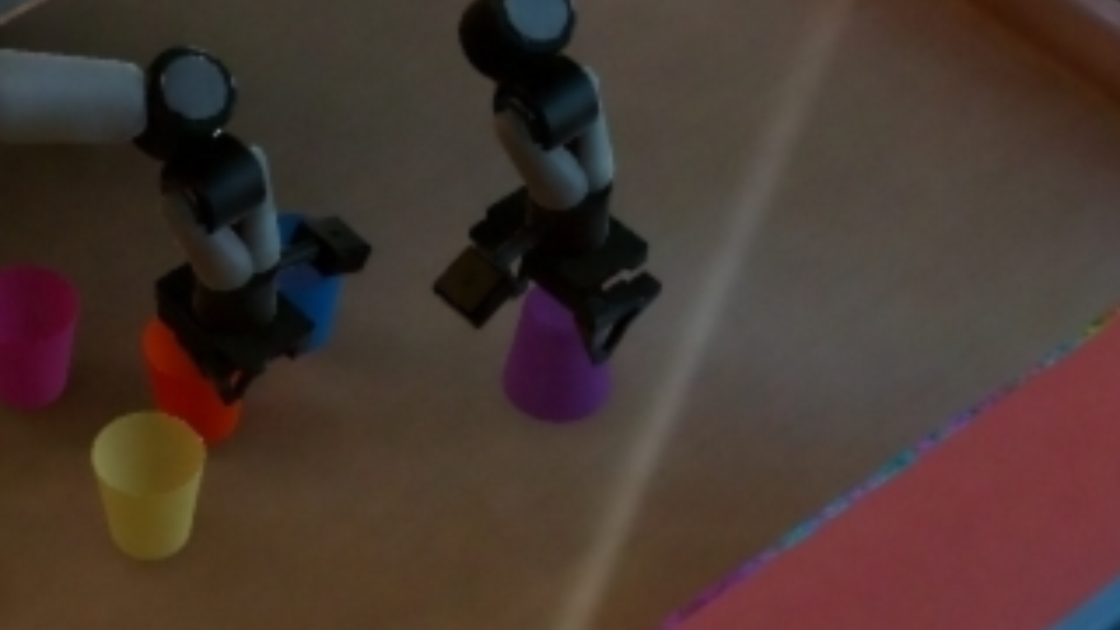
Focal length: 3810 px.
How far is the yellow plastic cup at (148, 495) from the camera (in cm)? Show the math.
True size ≈ 10.2 cm
Opposite edges: (148, 413), (148, 559)
Size in the image = 559 − 413 = 146 px
Distance = focal length × true size / size in the image = 3810 × 10.2 / 146 = 266.2 cm
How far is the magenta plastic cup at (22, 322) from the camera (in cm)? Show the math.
True size ≈ 10.4 cm
Opposite edges: (22, 266), (22, 409)
Size in the image = 409 − 266 = 143 px
Distance = focal length × true size / size in the image = 3810 × 10.4 / 143 = 277.1 cm
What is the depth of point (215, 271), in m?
2.56
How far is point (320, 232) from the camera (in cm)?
264.4
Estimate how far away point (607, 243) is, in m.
2.64
